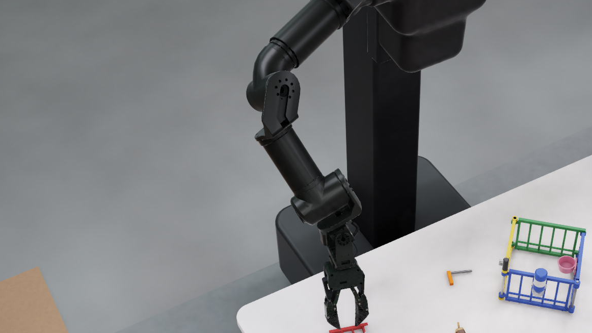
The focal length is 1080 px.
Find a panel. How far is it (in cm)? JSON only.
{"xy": [578, 230], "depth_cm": 258.1}
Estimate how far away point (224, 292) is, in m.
3.652
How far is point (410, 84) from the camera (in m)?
2.907
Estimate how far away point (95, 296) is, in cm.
366.3
